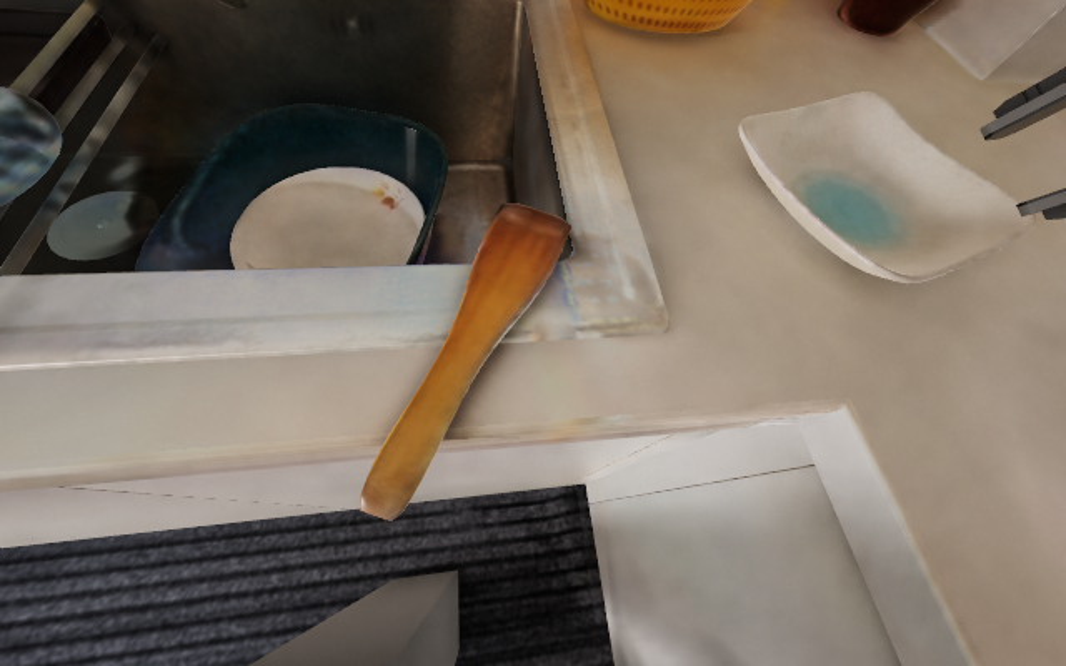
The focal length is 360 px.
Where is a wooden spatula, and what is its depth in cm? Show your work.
Location: (472, 338)
Endpoints: (385, 519), (540, 209)
Size in the image = sqrt((540 - 385)^2 + (519 - 209)^2) = 347 px
Physical size: about 19.3 cm
Distance = focal length * physical size / size in the image = 360 * 19.3 / 347 = 20.0 cm
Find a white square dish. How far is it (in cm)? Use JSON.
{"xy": [840, 164], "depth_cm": 30.4}
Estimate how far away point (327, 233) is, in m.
0.46
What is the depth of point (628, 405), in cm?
19.8
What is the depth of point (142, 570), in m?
0.78
